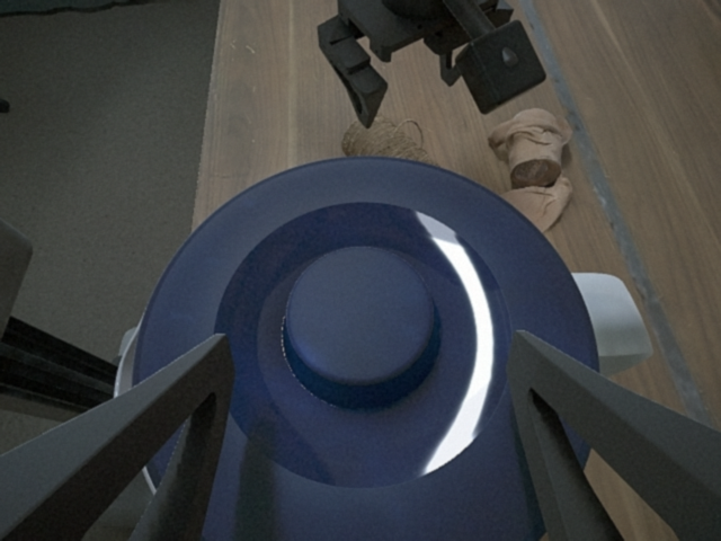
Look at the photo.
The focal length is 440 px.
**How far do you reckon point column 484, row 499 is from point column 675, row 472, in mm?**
75 millimeters

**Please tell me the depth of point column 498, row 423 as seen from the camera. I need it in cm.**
12.8 centimeters

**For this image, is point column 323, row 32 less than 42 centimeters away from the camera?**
Yes

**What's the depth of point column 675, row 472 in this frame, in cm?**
5.6 centimeters

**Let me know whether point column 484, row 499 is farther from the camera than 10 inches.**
No

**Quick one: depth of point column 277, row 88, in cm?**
59.0 centimeters

